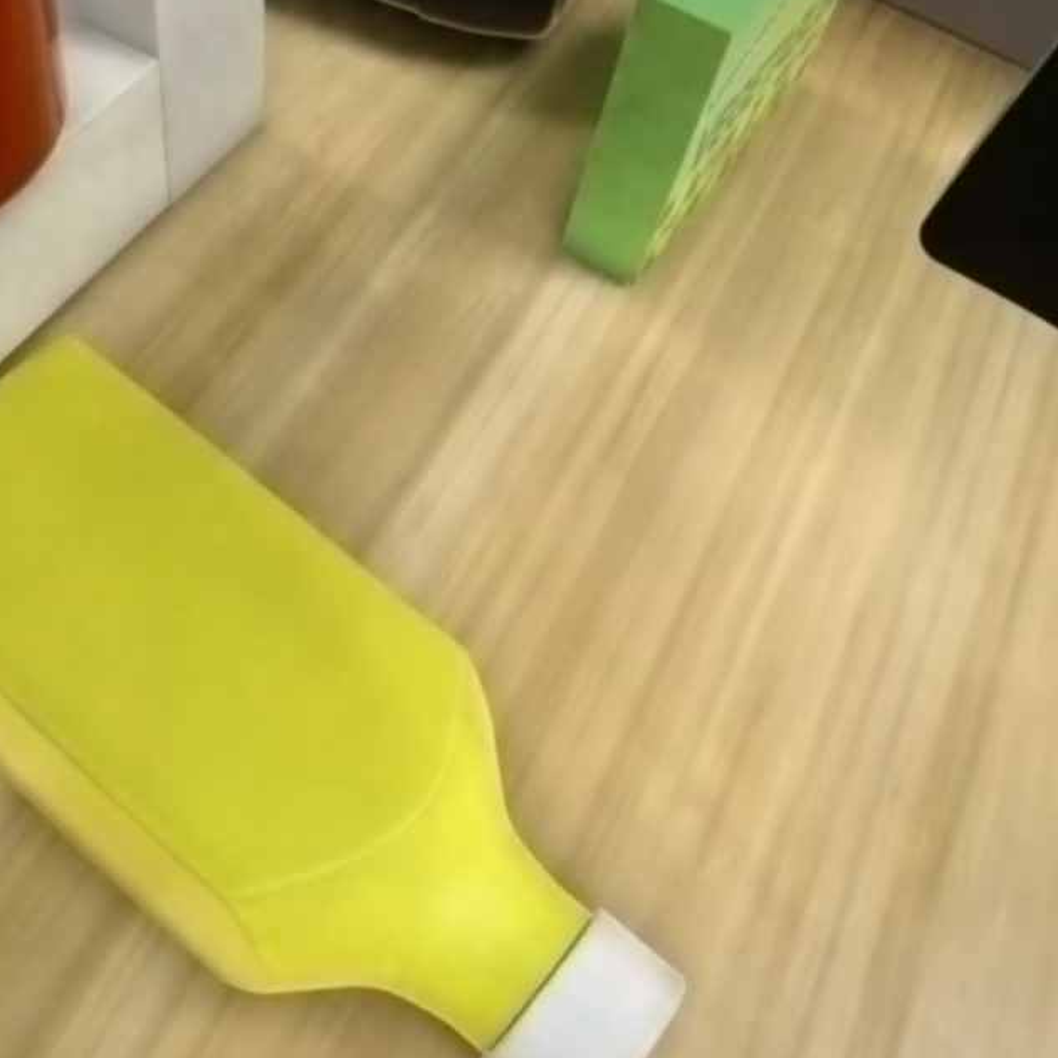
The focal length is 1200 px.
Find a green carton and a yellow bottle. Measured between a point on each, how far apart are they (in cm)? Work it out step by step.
Green carton: at (721, 17), depth ≈ 21.8 cm
Yellow bottle: at (39, 536), depth ≈ 17.2 cm
Gap across the image ≈ 14.4 cm
Depth gap = 21.8 - 17.2 = 4.6 cm
Total distance = √(gap across the image² + depth gap²) = √(14.4² + 4.6²) = 15.1 cm
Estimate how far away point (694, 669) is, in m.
0.220
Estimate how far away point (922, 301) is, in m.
0.278
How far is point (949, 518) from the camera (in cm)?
24.5
